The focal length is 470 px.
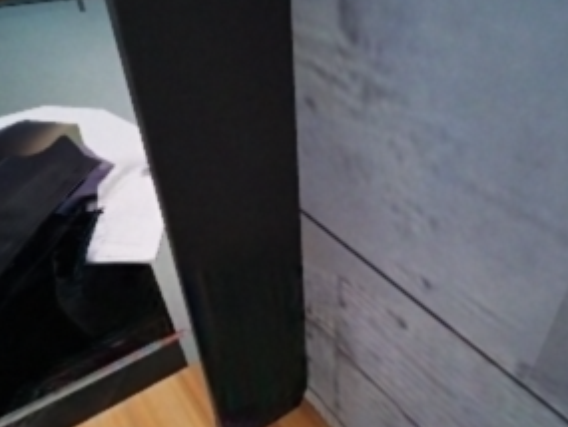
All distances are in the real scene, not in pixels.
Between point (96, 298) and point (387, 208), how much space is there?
0.334 meters

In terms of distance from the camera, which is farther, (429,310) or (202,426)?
(202,426)

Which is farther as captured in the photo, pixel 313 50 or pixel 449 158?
pixel 313 50

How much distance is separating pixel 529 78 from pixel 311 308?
13.3 cm

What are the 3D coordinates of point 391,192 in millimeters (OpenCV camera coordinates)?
(28, -5, 119)

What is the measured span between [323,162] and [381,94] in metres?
0.036

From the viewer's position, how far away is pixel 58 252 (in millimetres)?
395

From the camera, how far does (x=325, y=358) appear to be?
0.196 meters

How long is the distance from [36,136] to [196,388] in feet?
1.428

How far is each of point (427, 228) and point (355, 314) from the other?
0.058 meters

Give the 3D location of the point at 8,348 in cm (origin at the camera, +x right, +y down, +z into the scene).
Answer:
(-18.4, 9.2, 33.8)

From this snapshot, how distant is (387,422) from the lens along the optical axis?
16.8 centimetres

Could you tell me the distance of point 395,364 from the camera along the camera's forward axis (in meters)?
0.148

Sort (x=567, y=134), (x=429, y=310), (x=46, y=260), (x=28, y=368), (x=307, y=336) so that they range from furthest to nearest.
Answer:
(x=46, y=260)
(x=28, y=368)
(x=307, y=336)
(x=429, y=310)
(x=567, y=134)

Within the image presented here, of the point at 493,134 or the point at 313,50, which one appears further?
the point at 313,50

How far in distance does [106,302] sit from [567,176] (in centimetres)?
39.1

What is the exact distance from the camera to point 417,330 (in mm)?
130

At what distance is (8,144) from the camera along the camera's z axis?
0.552m

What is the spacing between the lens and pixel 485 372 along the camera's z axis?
0.364ft

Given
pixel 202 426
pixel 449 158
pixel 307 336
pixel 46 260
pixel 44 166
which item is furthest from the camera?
pixel 44 166

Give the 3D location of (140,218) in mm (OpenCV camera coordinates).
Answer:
(-134, 6, 467)

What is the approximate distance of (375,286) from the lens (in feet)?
0.464

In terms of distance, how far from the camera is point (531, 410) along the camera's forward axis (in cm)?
10.1
